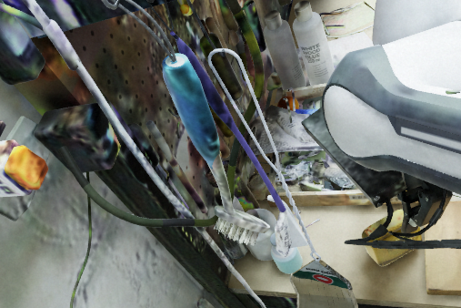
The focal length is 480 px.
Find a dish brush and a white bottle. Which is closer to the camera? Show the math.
Dish brush: at (231, 219), depth ≈ 52.3 cm
White bottle: at (310, 47), depth ≈ 88.2 cm
Comparison: 52.3 < 88.2
Closer to the camera: dish brush
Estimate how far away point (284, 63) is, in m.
0.923
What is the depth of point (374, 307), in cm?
77.5
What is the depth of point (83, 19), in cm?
39.7
